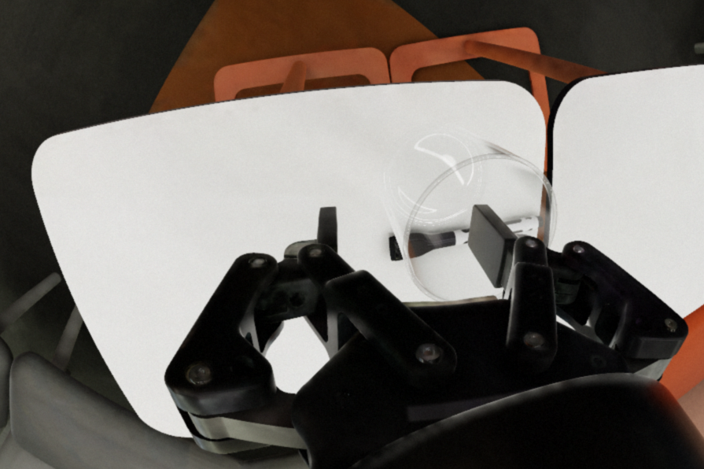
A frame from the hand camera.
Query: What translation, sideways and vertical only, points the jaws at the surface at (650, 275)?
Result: right by 31.9 centimeters; down by 12.5 centimeters
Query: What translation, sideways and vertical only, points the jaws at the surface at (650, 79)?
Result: right by 23.5 centimeters; up by 8.0 centimeters
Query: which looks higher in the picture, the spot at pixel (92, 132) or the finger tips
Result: the spot at pixel (92, 132)
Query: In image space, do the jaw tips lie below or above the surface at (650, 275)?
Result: above
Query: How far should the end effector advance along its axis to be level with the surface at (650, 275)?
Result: approximately 9.1 centimeters
